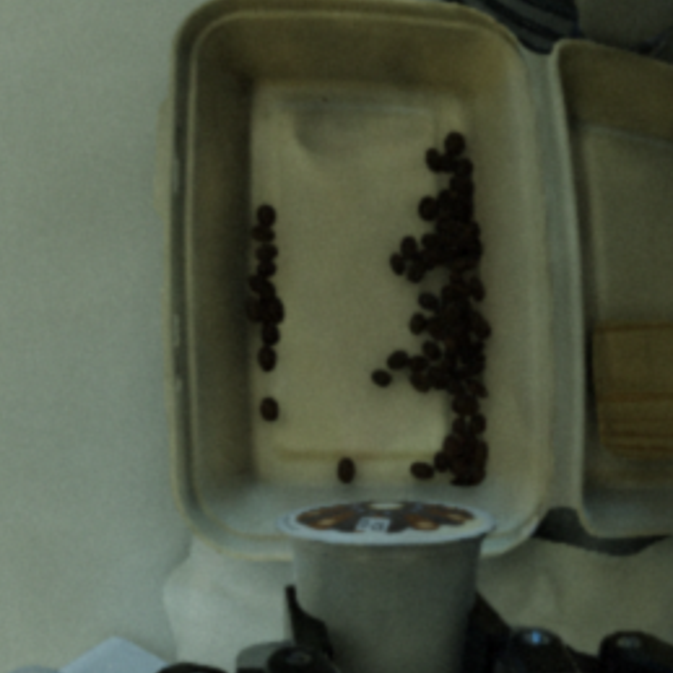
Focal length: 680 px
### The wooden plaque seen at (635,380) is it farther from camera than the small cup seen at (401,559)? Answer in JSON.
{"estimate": true}

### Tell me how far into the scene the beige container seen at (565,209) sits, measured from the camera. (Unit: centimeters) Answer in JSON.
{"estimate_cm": 28.1}

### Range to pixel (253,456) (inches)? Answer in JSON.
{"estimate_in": 11.6}

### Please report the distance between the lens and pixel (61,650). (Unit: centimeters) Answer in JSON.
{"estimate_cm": 27.4}

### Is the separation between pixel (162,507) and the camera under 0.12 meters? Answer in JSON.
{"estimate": false}

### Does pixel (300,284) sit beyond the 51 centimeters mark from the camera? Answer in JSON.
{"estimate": false}

